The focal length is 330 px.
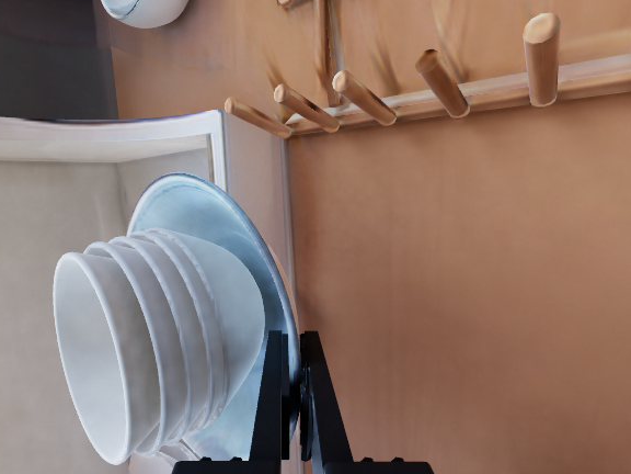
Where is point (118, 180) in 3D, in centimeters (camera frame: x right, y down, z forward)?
(-26.5, -7.6, 41.7)

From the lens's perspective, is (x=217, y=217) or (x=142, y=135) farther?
(x=142, y=135)

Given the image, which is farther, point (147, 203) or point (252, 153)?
point (252, 153)

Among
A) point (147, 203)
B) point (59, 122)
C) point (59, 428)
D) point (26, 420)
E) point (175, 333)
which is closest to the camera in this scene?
point (175, 333)

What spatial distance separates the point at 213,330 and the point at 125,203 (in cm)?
35.7

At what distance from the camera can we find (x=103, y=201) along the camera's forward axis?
1.318 ft

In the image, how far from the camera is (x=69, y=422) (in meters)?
0.385

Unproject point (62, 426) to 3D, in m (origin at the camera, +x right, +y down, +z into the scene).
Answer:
(-0.309, 0.230, 0.379)

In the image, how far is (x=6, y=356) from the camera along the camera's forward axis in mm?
328

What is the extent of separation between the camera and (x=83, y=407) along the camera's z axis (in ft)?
0.549

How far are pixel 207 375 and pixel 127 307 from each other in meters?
0.046

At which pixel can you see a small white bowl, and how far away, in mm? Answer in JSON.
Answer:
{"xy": [248, 319], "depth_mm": 163}

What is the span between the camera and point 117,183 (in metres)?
0.416

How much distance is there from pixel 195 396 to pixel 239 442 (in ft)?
0.226

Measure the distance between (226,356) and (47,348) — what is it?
358 millimetres

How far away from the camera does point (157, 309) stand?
128 mm

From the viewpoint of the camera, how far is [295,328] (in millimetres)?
133

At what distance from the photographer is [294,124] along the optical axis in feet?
0.843

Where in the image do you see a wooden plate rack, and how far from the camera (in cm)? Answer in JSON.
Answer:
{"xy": [478, 96], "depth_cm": 19.2}
